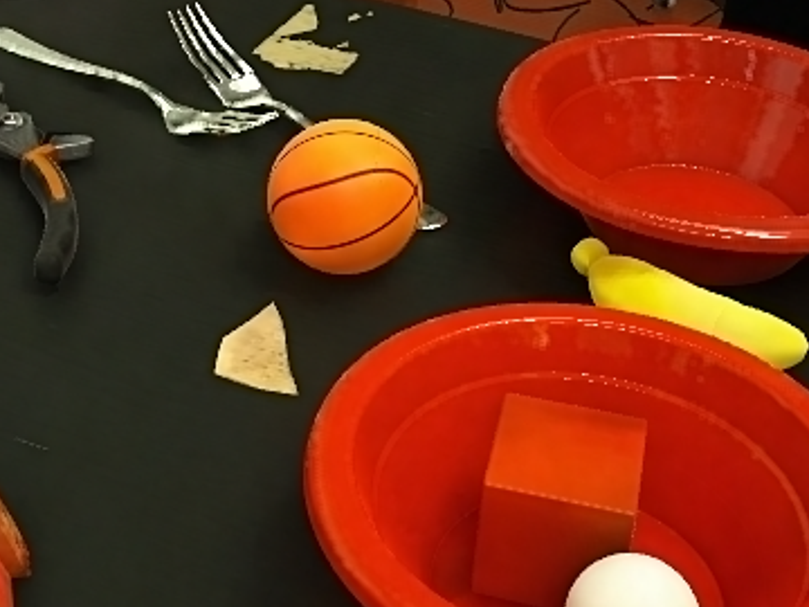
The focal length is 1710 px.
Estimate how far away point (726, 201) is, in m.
0.750
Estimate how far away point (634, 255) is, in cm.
69.5
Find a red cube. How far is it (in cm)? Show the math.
Pixel: (549, 477)
Edge pixels: (539, 606), (577, 407)
Span in pixels = √((577 − 539)² + (606 − 407)²) = 203 px
True span ≈ 6.3 cm
Depth = focal length × true span ÷ span in pixels = 1710 × 6.3 ÷ 203 = 53.1 cm
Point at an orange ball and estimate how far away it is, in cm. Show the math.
Pixel: (356, 196)
Edge pixels: (290, 141), (399, 251)
Span in pixels = √((399 − 290)² + (251 − 141)²) = 155 px
True span ≈ 6.1 cm
Depth = focal length × true span ÷ span in pixels = 1710 × 6.1 ÷ 155 = 67.3 cm
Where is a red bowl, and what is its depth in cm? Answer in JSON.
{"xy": [693, 151], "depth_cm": 77.5}
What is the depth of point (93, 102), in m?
0.808
